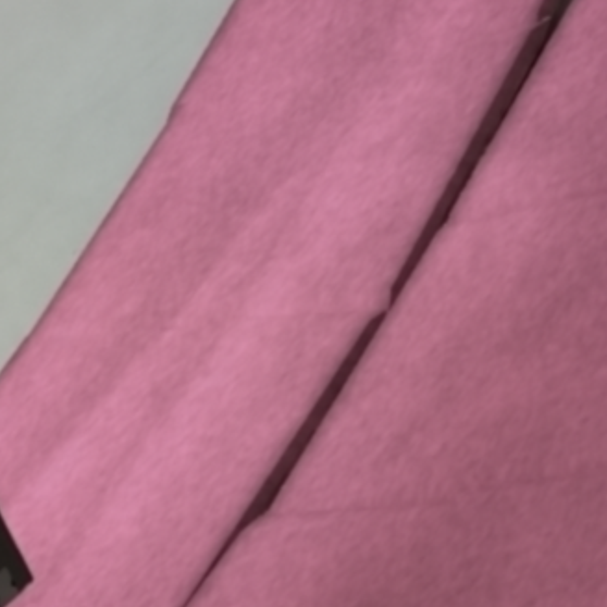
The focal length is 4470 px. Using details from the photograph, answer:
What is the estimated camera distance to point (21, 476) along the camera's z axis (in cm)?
92.7

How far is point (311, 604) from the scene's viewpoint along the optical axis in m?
0.820

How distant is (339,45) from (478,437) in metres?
0.176

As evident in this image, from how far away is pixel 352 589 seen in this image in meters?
0.816

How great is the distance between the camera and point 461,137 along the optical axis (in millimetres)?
916

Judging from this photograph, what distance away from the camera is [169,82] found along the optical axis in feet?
3.392

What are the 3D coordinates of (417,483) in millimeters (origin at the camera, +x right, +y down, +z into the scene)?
(21, 34, 829)

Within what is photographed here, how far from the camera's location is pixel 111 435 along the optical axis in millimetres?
916

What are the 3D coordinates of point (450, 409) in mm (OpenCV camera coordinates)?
(28, 20, 841)

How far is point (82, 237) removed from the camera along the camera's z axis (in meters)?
1.003

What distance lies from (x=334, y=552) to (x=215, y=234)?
0.141 meters

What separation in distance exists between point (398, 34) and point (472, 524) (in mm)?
188

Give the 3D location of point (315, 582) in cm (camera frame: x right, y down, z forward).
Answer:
(0.2, 5.1, 82.4)

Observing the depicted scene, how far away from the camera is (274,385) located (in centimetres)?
89.0

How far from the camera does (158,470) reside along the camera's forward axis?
0.893 m
